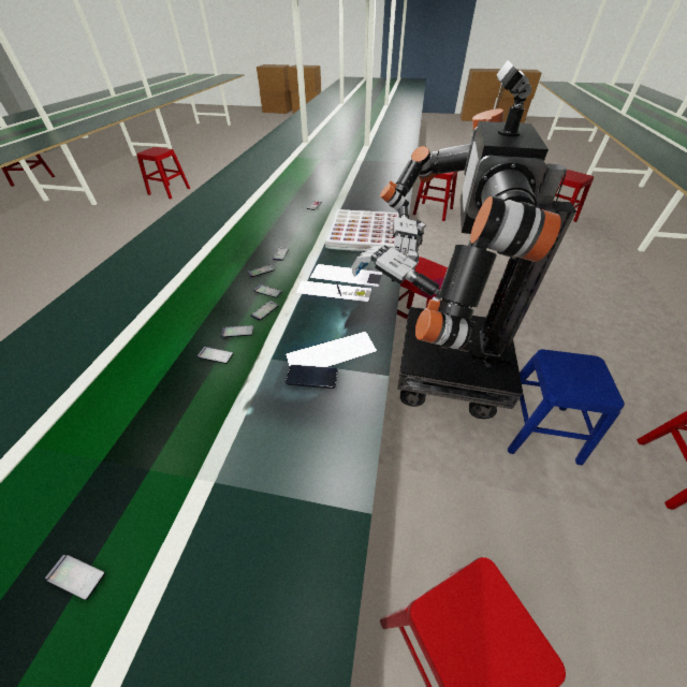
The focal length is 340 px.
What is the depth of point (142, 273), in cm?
156.7
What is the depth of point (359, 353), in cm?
119.8
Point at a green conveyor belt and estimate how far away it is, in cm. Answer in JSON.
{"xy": [166, 409], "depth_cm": 104.4}
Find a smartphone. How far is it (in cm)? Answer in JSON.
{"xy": [329, 374], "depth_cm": 111.8}
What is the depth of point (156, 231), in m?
1.856
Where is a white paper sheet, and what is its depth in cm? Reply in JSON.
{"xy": [354, 349], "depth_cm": 121.3}
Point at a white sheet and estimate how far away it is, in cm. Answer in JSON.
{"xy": [348, 291], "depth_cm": 145.7}
